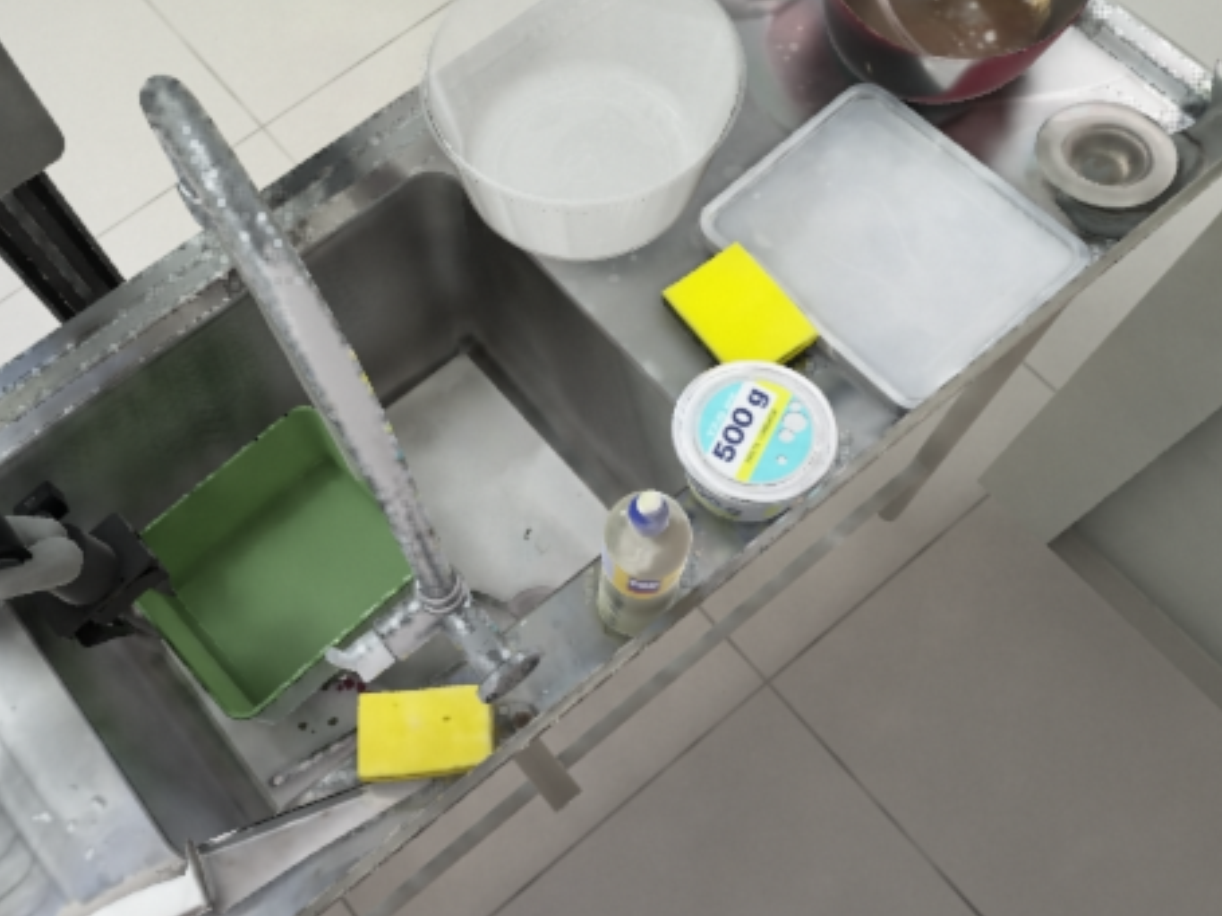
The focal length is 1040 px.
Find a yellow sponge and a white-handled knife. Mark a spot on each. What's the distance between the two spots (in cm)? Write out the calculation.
Yellow sponge: at (455, 718), depth ≈ 79.9 cm
White-handled knife: at (272, 844), depth ≈ 79.1 cm
Offset in the image plane ≈ 16.9 cm
Depth offset = 79.9 - 79.1 = 0.8 cm
Total distance = sqrt(offset in the image plane^2 + depth offset^2) = sqrt(16.9^2 + 0.8^2) = 16.9 cm
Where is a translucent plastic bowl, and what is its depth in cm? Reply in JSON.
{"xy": [543, 81], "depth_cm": 100.4}
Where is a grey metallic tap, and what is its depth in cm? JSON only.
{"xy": [377, 455], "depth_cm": 35.9}
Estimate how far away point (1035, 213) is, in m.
0.92
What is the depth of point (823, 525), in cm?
180.0
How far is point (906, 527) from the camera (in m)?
1.79
